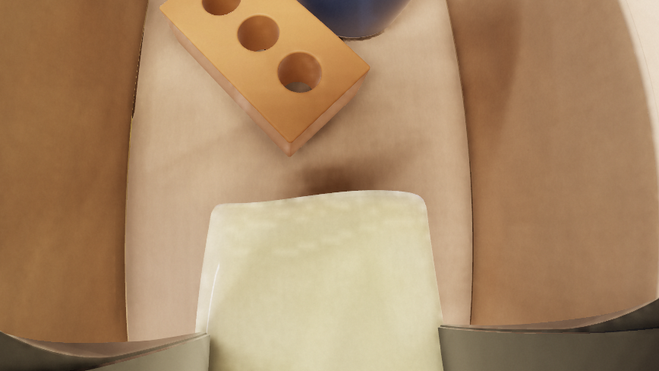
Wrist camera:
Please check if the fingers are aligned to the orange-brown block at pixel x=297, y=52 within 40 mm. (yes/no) no
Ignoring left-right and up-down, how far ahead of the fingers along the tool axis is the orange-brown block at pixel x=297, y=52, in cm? 9.6 cm
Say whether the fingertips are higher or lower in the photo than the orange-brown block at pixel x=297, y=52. lower
